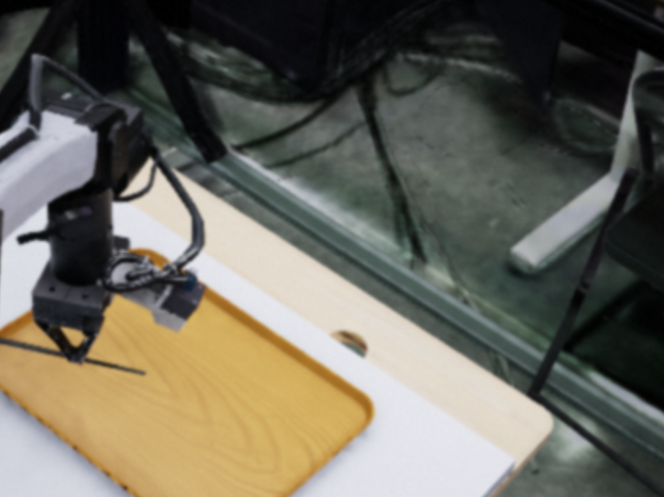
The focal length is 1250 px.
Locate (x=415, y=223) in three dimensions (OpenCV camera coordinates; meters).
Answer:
(0.171, -0.052, 2.571)

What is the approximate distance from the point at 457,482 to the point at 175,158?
4.987 ft

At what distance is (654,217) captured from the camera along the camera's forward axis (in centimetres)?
196.5

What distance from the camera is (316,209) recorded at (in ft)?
8.374

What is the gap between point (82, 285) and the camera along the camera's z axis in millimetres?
1151

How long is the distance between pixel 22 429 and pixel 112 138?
39.0cm

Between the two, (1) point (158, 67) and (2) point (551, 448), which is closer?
(2) point (551, 448)

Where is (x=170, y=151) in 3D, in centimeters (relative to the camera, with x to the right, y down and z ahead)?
(-34.4, -20.7, 268.6)

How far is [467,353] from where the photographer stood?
231.5 centimetres

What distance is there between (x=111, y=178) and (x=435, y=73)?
202.9 centimetres

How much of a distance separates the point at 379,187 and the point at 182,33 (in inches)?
28.18

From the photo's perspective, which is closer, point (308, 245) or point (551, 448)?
point (551, 448)

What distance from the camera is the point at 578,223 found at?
2.595 metres

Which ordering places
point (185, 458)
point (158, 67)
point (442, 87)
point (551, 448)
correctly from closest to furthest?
point (185, 458) → point (551, 448) → point (158, 67) → point (442, 87)

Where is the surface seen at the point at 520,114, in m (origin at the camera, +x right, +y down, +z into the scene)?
(0.440, -0.313, 2.912)

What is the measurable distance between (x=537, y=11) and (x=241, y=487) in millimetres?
1791

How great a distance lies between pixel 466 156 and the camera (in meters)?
2.775

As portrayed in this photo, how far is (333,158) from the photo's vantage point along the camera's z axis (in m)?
2.724

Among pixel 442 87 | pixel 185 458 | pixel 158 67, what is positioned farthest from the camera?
pixel 442 87

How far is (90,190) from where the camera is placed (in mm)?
1088

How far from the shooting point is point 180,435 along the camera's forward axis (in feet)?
4.256

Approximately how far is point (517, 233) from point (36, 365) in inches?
56.48

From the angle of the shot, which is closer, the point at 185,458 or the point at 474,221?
the point at 185,458
